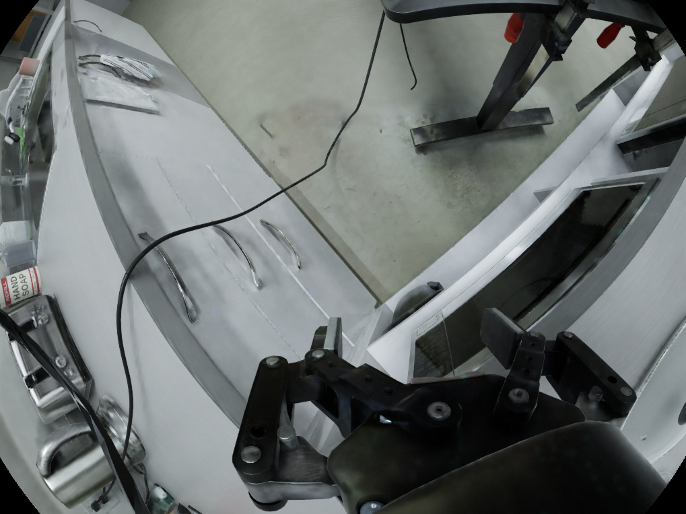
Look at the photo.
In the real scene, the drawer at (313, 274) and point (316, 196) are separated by 48.6 centimeters, point to point.
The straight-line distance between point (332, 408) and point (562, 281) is 34.2 centimeters.
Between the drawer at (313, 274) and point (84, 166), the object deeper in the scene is the drawer at (313, 274).
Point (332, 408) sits 10.0 centimeters from the camera.
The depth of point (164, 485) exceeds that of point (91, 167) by 10.8 centimeters.
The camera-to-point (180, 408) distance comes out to 29.5 centimeters.
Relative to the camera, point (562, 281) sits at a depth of 27.7 centimeters.
